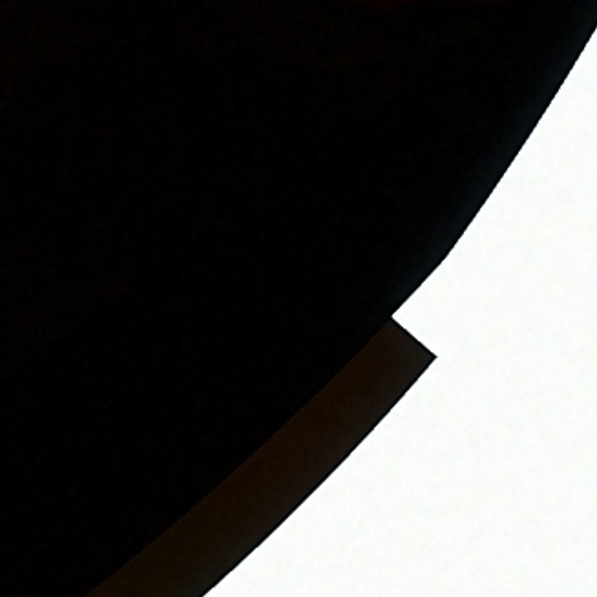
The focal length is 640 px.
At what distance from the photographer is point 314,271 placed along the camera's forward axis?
1.460 ft

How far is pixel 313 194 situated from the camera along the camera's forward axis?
316 mm

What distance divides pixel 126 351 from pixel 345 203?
16.7 cm

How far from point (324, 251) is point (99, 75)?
7.77 inches

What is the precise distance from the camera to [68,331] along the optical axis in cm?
21.6

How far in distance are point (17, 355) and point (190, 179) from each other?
0.331ft

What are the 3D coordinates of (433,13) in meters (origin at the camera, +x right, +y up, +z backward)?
(0.083, 0.166, -0.349)

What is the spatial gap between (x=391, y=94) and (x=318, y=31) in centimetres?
5.5

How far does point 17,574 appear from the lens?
467 millimetres

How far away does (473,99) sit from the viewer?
1.533 ft

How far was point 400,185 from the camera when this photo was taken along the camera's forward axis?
0.469 m

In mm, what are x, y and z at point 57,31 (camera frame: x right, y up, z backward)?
(-121, 129, -282)

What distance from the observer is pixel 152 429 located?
0.423 meters

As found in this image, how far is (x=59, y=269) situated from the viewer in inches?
8.90

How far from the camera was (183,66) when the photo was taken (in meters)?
0.287

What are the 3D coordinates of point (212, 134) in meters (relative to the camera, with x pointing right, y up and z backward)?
(-0.038, 0.071, -0.271)
